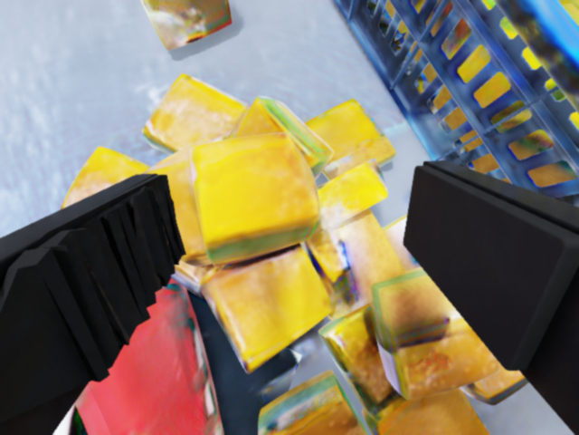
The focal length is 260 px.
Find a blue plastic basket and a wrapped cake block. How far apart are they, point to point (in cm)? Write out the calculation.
Blue plastic basket: pixel (529, 20), depth ≈ 14.1 cm
Wrapped cake block: pixel (255, 179), depth ≈ 15.6 cm
Gap in the image plane ≈ 17.5 cm
Depth gap = 15.6 - 14.1 = 1.5 cm
Distance = √(gap in the image plane² + depth gap²) = √(17.5² + 1.5²) = 17.6 cm
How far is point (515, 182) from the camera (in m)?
0.20
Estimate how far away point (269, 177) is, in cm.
15.8
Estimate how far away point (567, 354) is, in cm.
3.8
